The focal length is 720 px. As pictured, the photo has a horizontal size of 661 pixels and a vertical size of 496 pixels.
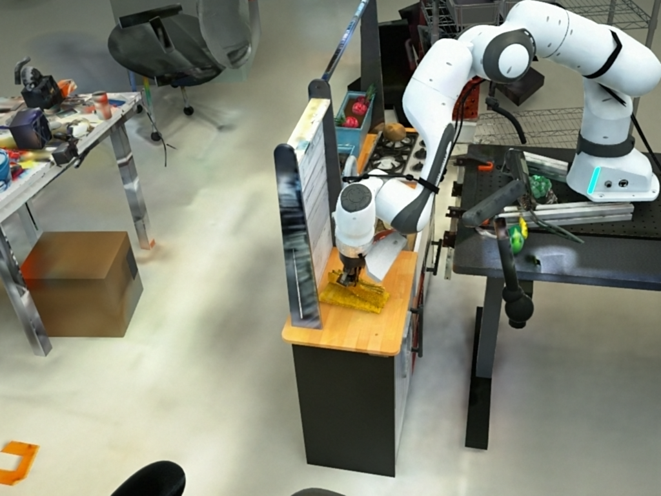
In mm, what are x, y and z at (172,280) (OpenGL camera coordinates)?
(-640, -132, -2899)

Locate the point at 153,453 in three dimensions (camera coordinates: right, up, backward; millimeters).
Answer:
(-550, -638, -2236)

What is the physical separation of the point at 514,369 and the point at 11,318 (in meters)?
1.889

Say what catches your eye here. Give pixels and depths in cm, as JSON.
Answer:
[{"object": "yellow towel", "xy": [375, 303], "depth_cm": 183.8}]

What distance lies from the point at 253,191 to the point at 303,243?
178.7 cm

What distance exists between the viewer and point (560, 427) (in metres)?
2.228

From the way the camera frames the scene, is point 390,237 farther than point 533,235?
No

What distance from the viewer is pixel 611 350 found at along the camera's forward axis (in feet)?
8.098

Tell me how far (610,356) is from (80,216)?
232.9 cm

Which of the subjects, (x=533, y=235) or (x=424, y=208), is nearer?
(x=424, y=208)

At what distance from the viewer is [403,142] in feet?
8.040

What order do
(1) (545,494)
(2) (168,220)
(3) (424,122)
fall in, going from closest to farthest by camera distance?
(3) (424,122), (1) (545,494), (2) (168,220)

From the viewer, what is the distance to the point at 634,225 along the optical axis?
1.806 metres

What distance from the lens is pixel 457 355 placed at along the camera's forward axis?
8.167 feet

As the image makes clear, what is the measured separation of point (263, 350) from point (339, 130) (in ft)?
2.721

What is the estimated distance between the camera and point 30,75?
101.11 inches

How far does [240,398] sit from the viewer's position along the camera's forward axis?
94.17 inches

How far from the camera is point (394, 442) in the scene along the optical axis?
201.5 centimetres
